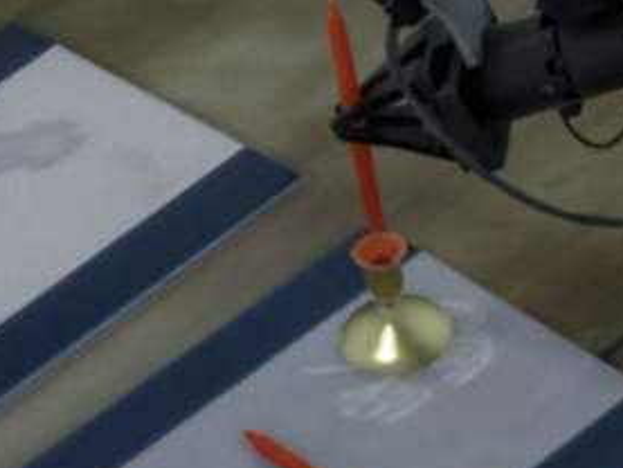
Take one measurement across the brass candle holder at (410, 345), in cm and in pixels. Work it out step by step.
Actual span: about 8.6 cm
Opposite edges: (395, 234), (395, 373)
Span in pixels = 373 - 234 = 139 px
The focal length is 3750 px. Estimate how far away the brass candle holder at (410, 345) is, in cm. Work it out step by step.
Distance from the camera = focal length * actual span / span in pixels = 3750 * 8.6 / 139 = 232.0 cm
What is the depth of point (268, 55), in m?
2.59
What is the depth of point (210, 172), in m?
2.49
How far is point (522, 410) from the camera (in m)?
2.26
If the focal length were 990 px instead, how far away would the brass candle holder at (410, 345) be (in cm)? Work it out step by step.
Distance from the camera = focal length * actual span / span in pixels = 990 * 8.6 / 139 = 61.3 cm
